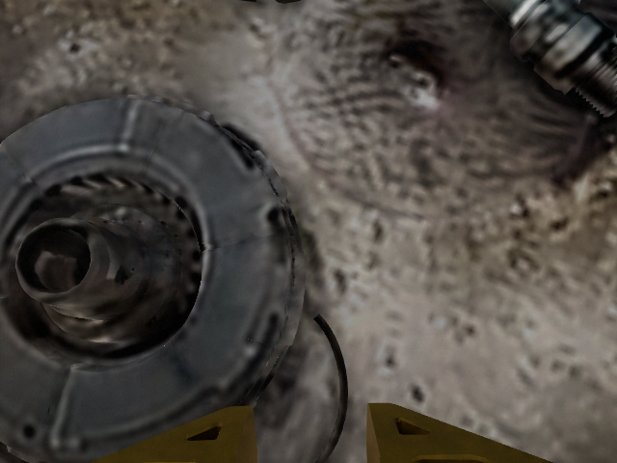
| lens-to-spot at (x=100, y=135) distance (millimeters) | 137 |
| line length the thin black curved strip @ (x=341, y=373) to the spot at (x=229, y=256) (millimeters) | 44 |
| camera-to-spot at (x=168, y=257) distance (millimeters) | 129 |
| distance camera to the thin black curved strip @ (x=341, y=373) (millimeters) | 133 |
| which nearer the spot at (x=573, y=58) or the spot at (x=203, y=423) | spot at (x=203, y=423) |
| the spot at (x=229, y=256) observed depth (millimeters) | 129 |
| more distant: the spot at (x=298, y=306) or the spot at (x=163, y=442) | spot at (x=298, y=306) |
